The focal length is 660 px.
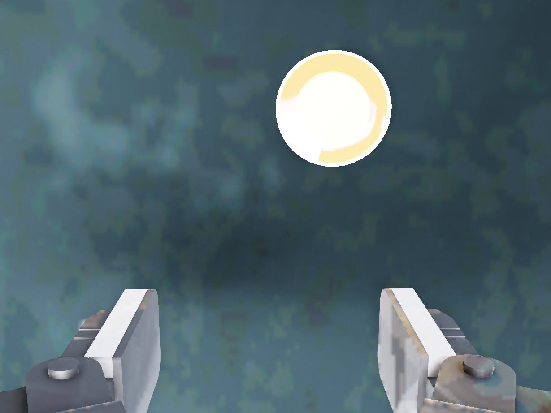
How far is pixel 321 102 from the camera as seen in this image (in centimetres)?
16.6

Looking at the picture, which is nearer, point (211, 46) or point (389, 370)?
point (389, 370)

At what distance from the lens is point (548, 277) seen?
18.5cm

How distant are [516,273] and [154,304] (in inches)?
3.98

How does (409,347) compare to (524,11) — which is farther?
(524,11)

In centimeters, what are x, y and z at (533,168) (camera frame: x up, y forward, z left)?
(1.0, 17.8, -6.9)

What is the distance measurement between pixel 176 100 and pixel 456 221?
0.082 meters

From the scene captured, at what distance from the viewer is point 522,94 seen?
0.173 metres

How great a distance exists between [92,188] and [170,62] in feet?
0.131

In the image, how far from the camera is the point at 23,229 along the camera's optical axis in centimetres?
17.9

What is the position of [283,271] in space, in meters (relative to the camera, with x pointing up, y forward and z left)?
(-0.018, 0.183, -0.002)

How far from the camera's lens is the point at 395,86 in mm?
172

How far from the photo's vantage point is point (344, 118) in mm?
167

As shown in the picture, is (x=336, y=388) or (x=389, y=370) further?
(x=336, y=388)

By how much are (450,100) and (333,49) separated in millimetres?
34

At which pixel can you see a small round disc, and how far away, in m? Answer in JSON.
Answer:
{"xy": [312, 121], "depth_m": 0.167}

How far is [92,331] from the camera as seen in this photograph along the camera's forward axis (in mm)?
135

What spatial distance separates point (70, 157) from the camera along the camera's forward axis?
6.89 inches
